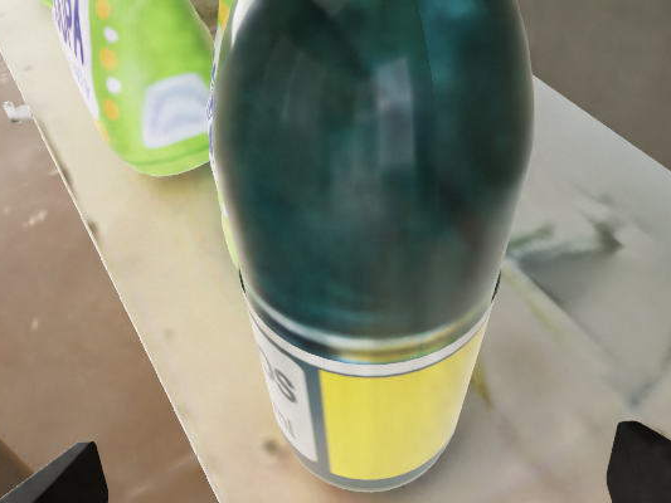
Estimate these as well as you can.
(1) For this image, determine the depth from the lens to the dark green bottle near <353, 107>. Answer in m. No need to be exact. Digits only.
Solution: 0.12
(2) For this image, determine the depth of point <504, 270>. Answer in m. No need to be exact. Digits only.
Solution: 0.32
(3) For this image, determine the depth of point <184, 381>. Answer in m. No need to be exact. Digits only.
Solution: 0.29
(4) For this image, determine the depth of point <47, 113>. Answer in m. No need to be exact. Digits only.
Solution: 0.42
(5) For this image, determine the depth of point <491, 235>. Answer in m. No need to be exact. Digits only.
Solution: 0.15
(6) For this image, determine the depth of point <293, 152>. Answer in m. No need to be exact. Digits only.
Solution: 0.12
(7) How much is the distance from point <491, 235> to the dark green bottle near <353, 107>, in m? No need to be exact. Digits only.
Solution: 0.05
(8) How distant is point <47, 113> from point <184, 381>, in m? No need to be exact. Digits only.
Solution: 0.23
